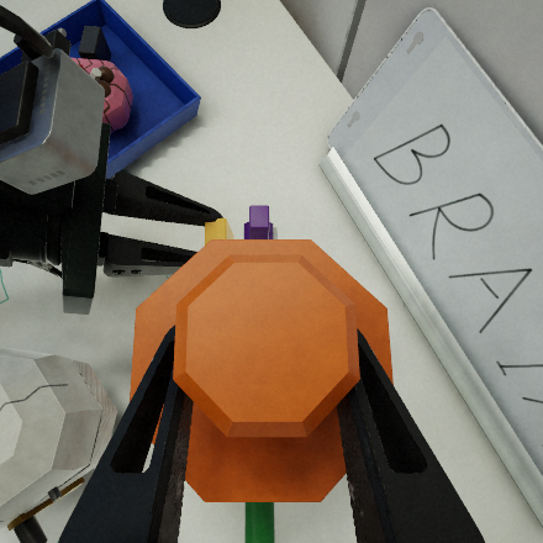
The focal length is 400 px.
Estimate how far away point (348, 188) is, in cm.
34.0
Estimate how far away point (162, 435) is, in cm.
9.4
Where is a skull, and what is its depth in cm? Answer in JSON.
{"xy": [29, 530], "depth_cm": 22.6}
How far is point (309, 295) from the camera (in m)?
0.10
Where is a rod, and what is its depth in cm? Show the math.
Position in the image: (264, 541)
Edge pixels: (244, 538), (274, 538)
Apparent size = 274 - 244 = 30 px
Real size ~ 1.5 cm
Distance from the camera = focal length * real size / apparent size = 400 * 1.5 / 30 = 20.0 cm
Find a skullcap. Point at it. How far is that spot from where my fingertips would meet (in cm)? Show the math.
Where the fingertips would meet: pixel (263, 333), depth ~ 13.3 cm
Skullcap: pixel (3, 469), depth ~ 18.9 cm
Forward = object depth - fingertip depth = 18.9 - 13.3 = 5.6 cm
Right of the fingertips ~ -12.1 cm
Down from the fingertips ~ 6.9 cm
Total distance = sqrt(forward**2 + right**2 + down**2) = sqrt(5.6**2 + (-12.1)**2 + 6.9**2) = 15.0 cm
